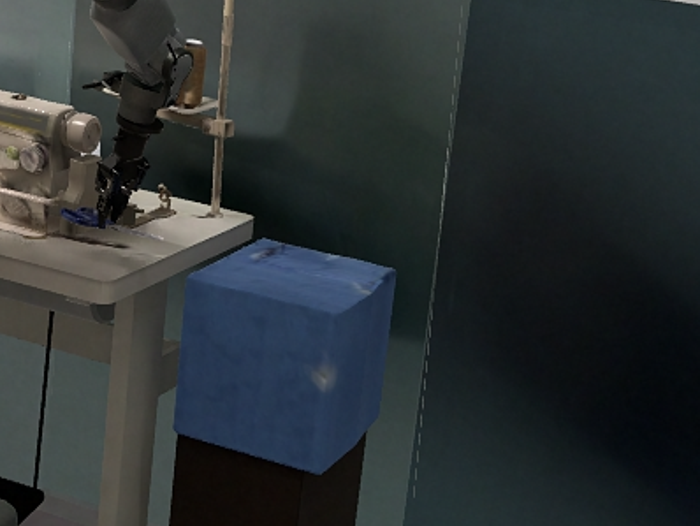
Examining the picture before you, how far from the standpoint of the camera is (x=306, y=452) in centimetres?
284.8

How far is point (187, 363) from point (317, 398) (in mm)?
249

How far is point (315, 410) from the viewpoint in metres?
2.822

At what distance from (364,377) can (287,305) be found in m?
0.239

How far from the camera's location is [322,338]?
109.69 inches

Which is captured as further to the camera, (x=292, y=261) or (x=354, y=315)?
(x=292, y=261)

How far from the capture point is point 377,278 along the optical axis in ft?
9.746

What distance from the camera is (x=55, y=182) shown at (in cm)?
296.4

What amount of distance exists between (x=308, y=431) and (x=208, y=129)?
597 mm

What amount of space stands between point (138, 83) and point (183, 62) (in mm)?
90

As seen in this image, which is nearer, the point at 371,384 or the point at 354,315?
the point at 354,315

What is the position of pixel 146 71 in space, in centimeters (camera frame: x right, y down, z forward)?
(-31.3, -29.5, 257.5)

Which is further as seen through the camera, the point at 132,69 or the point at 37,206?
the point at 37,206

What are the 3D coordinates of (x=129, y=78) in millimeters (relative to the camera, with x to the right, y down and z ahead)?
(-345, -289, 2618)

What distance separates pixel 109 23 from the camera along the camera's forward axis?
7.833 feet

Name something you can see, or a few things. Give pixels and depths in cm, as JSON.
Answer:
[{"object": "blue block", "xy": [261, 361], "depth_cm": 284.3}, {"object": "cream sewing machine", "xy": [85, 139], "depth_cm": 282.7}, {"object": "beige thread stand", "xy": [206, 124], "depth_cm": 304.9}]

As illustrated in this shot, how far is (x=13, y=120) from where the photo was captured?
9.366ft

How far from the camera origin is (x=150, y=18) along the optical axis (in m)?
2.431
